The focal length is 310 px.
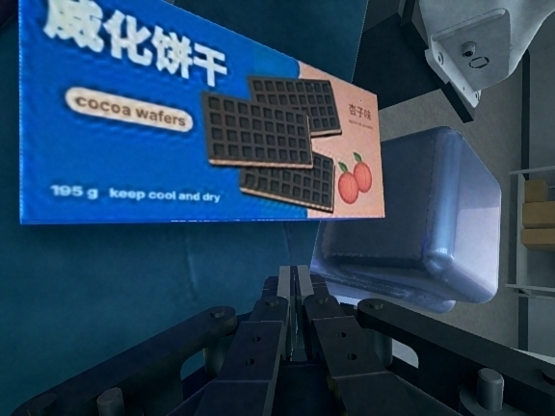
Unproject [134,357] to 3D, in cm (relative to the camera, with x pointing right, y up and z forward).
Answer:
(-3.8, -4.0, 8.4)

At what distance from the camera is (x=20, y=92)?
0.105 m

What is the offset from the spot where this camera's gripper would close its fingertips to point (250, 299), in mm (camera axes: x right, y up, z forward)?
(-26, -21, 56)

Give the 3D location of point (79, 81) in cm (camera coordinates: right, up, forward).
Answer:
(-7.1, 4.6, 11.5)

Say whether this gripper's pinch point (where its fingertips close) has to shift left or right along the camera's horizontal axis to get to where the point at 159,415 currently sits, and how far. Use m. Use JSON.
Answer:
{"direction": "left", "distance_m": 0.040}

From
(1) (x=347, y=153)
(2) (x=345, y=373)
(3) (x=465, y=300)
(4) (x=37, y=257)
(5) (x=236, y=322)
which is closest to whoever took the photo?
(2) (x=345, y=373)

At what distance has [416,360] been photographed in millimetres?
225

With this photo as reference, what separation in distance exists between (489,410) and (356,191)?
0.512 ft

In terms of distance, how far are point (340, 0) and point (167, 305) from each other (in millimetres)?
303

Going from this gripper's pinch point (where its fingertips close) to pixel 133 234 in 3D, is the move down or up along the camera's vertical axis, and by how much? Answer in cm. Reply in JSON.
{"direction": "up", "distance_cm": 2.6}

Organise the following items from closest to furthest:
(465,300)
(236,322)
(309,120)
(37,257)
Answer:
(236,322) < (37,257) < (309,120) < (465,300)

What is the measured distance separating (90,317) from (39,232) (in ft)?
0.147

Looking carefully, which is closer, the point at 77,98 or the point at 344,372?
the point at 344,372

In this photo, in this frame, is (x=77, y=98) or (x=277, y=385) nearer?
(x=277, y=385)

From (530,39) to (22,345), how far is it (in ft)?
1.815

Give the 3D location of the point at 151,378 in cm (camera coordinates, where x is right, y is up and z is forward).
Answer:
(-3.2, -4.4, 8.1)

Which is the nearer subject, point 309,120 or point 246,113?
point 246,113

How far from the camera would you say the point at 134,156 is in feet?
0.408

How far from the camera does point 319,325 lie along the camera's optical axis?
3.30 inches

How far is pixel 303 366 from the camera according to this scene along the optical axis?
7.7cm

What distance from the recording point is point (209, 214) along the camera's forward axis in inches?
5.60

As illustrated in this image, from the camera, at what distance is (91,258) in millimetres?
152

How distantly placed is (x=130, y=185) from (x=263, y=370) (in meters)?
0.089

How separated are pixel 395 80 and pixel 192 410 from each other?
49.8cm

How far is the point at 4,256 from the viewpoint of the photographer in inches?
5.24

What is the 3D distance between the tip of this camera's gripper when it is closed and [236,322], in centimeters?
4.8

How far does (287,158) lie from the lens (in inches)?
6.86
